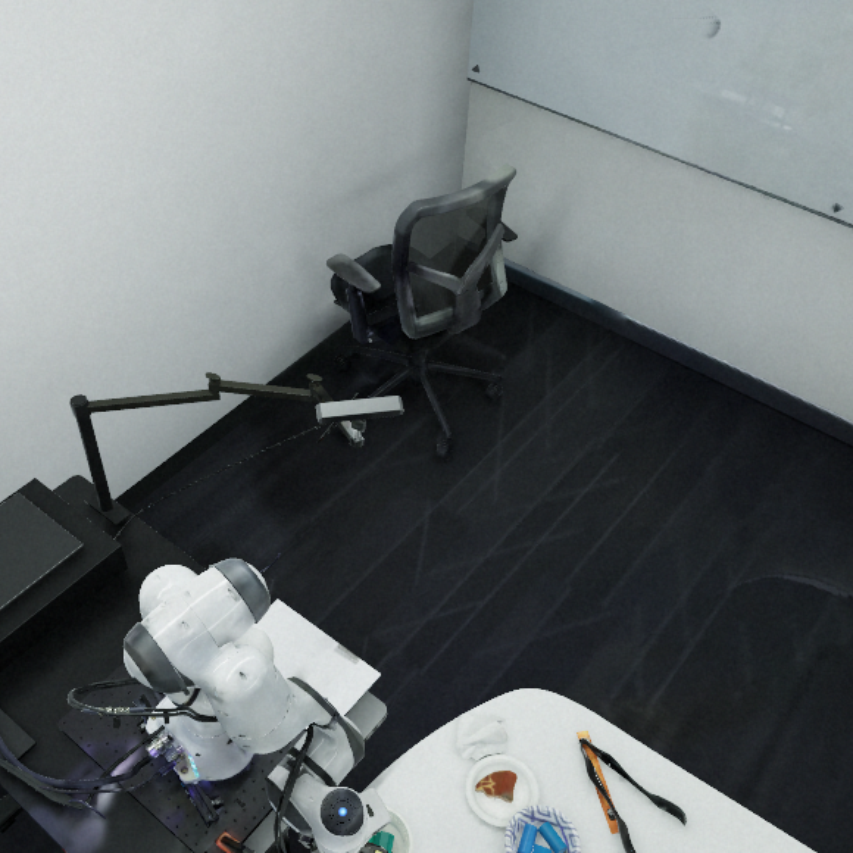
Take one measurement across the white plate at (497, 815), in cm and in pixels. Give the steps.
True size ≈ 15.1 cm
Edges: (472, 808), (528, 767)
Size in pixels = √((528 - 472)² + (808 - 767)²) = 69 px
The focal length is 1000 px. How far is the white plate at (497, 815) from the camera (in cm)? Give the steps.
Depth = focal length · true size / size in pixels = 1000 · 15.1 / 69 = 218.8 cm
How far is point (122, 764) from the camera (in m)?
1.97
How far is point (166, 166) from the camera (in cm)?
294.9
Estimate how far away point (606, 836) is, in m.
2.05
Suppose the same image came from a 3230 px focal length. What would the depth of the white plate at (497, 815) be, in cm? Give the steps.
Depth = focal length · true size / size in pixels = 3230 · 15.1 / 69 = 706.9 cm
